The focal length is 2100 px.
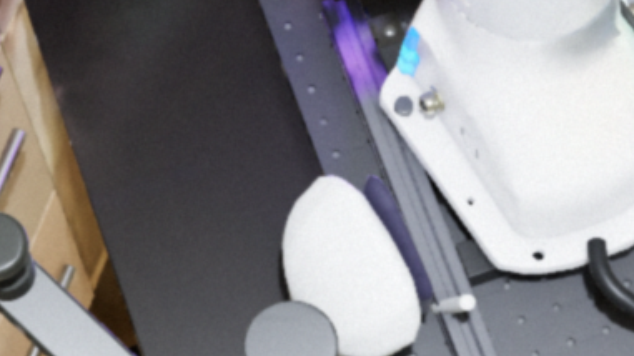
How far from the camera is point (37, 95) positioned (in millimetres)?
1694

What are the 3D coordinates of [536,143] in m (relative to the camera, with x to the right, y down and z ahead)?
(0.137, -0.021, 1.303)

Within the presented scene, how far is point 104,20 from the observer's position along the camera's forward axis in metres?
1.479

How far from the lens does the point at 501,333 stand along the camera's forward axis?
138.2 cm

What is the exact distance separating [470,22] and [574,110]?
0.295 ft

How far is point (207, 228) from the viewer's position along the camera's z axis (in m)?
1.423

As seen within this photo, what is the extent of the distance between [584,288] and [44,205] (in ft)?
1.941

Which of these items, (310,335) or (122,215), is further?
(122,215)

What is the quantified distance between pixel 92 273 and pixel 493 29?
89.6 centimetres

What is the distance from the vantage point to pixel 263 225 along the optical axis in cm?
142.4

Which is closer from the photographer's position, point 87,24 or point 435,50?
point 435,50

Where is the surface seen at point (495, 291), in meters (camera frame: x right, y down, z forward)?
(0.119, 0.076, 1.393)

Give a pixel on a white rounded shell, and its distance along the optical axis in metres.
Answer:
(356, 245), 1.277 metres

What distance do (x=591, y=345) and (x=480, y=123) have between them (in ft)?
0.580

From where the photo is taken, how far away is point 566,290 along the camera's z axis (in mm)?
1393

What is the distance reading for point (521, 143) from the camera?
130.5 centimetres

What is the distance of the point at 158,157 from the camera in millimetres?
1441

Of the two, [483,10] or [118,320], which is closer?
[483,10]
